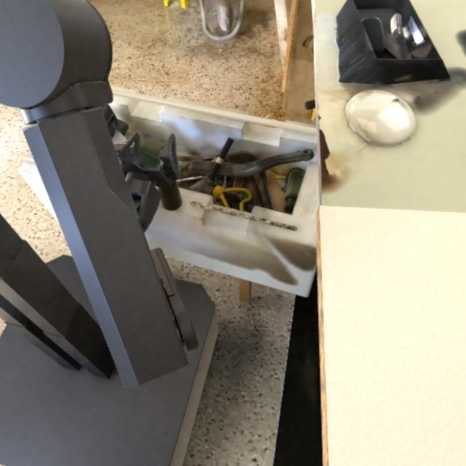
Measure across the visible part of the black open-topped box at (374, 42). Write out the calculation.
True size: about 18.4 cm
Opposite edges: (335, 42), (432, 42)
Size in pixels = 432 - 335 = 97 px
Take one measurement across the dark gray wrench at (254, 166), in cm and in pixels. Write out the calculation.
True size: about 25.8 cm
Opposite edges: (217, 172), (313, 157)
Size in pixels = sqrt((313 - 217)^2 + (172 - 157)^2) = 97 px
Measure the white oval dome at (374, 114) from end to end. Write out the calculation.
True size: about 12.4 cm
Opposite edges: (348, 101), (411, 133)
Size in pixels = sqrt((411 - 348)^2 + (133 - 101)^2) = 71 px
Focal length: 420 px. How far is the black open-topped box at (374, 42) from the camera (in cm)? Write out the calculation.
Distance from the camera = focal length * true size / size in pixels = 420 * 18.4 / 97 = 79.7 cm
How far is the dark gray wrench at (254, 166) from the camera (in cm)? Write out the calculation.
Distance from the camera = focal length * true size / size in pixels = 420 * 25.8 / 97 = 111.7 cm
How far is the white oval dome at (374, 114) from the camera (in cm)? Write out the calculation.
Distance from the camera = focal length * true size / size in pixels = 420 * 12.4 / 71 = 73.4 cm
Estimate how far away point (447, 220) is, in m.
0.63
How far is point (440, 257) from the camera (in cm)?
59.6
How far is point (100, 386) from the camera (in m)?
1.16
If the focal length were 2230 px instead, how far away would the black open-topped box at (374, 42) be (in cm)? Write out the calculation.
Distance from the camera = focal length * true size / size in pixels = 2230 * 18.4 / 97 = 423.0 cm
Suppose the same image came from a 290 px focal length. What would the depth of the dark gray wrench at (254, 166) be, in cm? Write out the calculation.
Distance from the camera = focal length * true size / size in pixels = 290 * 25.8 / 97 = 77.1 cm
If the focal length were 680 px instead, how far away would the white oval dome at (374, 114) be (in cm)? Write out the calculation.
Distance from the camera = focal length * true size / size in pixels = 680 * 12.4 / 71 = 118.8 cm
